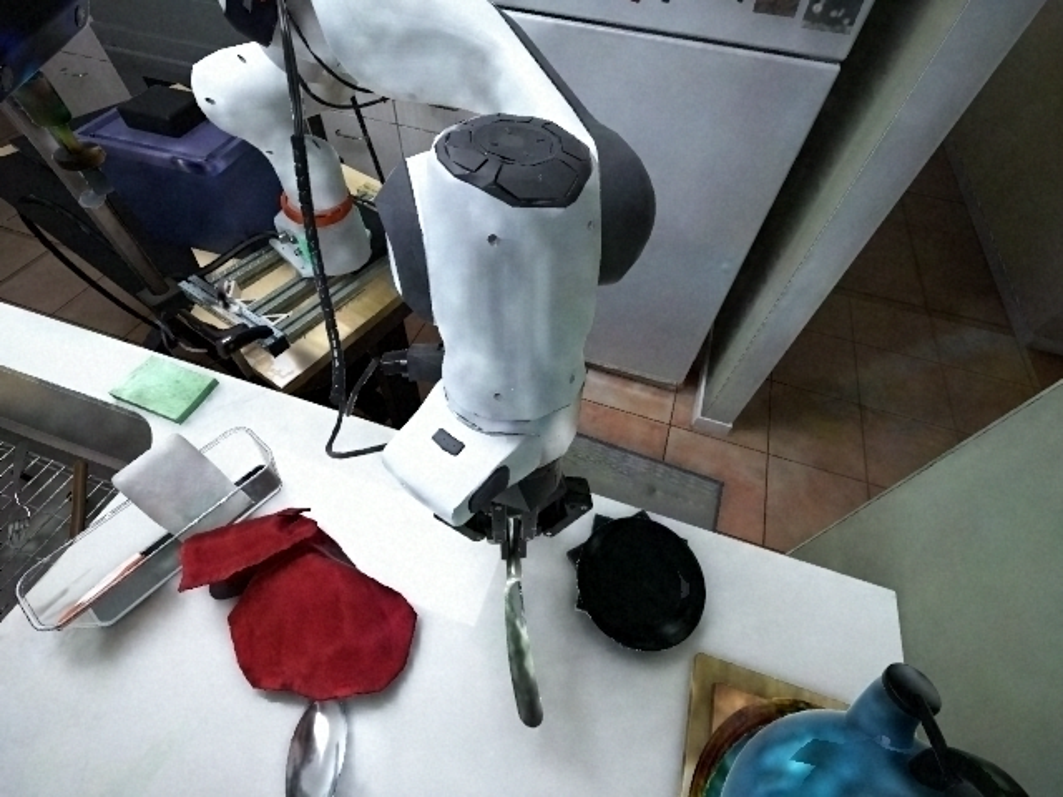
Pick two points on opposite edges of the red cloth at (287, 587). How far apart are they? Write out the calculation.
Physical size: about 21.3 cm
Edge pixels: (237, 522), (368, 693)
Size in the image = sqrt((368 - 237)^2 + (693 - 522)^2) = 215 px
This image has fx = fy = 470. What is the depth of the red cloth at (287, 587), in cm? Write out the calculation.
Depth = focal length * physical size / size in the image = 470 * 21.3 / 215 = 46.6 cm
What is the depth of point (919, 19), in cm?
88.3
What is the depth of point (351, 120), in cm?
159.9
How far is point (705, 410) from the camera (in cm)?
169.1
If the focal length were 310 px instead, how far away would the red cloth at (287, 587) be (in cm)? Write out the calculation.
Depth = focal length * physical size / size in the image = 310 * 21.3 / 215 = 30.7 cm
